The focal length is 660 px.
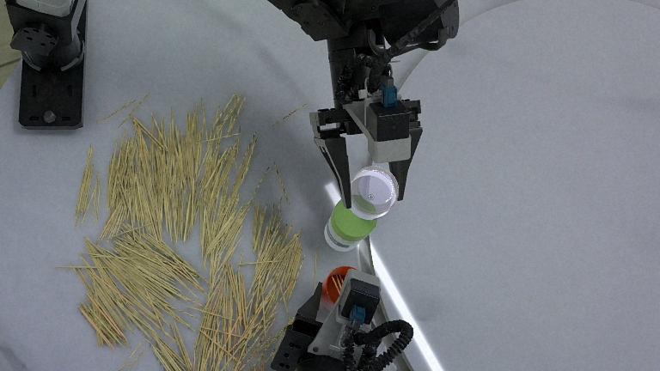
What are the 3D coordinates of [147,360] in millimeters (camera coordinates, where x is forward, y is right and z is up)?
(724, -201, -193)

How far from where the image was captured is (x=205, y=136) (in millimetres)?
815

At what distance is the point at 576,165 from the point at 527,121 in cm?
8.5

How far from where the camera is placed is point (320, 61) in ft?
2.875

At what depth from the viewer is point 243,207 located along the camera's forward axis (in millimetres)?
794

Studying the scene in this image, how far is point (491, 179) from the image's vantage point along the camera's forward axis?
0.830 metres

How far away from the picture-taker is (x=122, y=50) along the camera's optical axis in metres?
0.835

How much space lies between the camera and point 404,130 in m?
0.556

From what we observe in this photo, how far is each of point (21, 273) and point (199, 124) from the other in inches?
10.52

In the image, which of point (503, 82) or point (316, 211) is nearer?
point (316, 211)

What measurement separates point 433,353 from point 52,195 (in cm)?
47.6

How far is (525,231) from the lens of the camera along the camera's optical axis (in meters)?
0.815

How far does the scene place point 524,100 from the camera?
87.5 cm

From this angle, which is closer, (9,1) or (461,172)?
(9,1)

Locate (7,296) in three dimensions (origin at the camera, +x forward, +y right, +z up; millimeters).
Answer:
(721, -354, -122)

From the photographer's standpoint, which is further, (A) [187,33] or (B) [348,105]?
(A) [187,33]

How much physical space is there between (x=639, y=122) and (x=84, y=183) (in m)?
0.725
